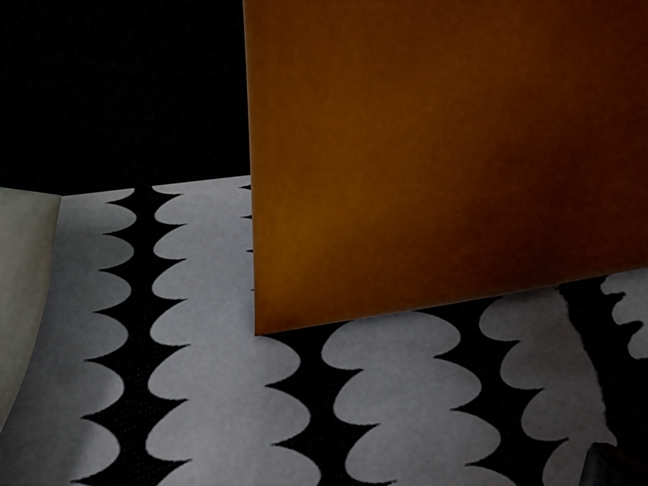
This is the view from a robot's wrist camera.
How far in front of the tool tip does point 41,234 sit along the tool axis, ignoring sideways offset?
1. 8.6cm
2. 12.7cm
2.
Fingertips to point 124,97, what's the distance?
1. 35.9cm
2. 22.5cm
3. 57.2cm
4. 91.4cm
2.
Sideways distance, fingertips to point 605,440?
1. 11.5cm to the right
2. 11.5cm to the left
1.
What's the camera's distance to point 605,440?
1. 22.2cm
2. 38.7cm
1.
What lateral correction lines the TCP up with point 41,234?
1. 8.9cm to the right
2. 8.9cm to the left
2.
